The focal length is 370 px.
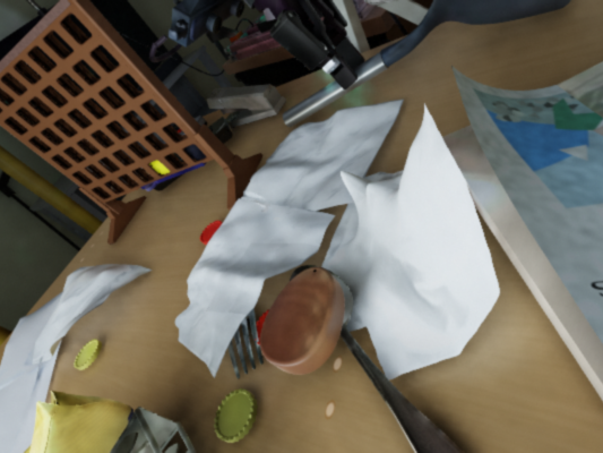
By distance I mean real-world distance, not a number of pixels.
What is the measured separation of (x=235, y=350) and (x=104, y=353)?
0.622ft

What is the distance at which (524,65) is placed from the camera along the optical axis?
0.324 metres

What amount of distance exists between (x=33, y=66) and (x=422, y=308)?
0.461 meters

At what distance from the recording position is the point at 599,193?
6.86 inches

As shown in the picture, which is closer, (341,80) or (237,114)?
(341,80)

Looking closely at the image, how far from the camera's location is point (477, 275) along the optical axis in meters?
0.183

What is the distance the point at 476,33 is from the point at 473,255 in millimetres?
341

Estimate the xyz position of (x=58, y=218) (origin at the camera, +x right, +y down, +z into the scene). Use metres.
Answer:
(-1.205, -0.042, 1.900)

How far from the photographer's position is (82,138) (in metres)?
0.480

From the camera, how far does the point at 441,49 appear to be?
42.6 centimetres

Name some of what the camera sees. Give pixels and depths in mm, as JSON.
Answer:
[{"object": "crumpled white tissue", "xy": [444, 275], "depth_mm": 201}, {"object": "metal fork", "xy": [246, 334], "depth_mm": 287}, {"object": "creased strip", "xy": [286, 232], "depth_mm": 335}, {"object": "brown game rack", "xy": [102, 196], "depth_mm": 586}, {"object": "yellow disc", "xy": [237, 421], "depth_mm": 245}]

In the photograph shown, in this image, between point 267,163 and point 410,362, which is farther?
point 267,163

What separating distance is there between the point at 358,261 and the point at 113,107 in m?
0.338

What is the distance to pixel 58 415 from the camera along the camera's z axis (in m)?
0.173

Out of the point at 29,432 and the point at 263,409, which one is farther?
the point at 29,432

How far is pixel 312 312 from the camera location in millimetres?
230

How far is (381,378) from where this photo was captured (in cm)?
19.9

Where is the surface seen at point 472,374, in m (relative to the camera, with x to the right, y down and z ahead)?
(0.090, 0.077, 0.187)
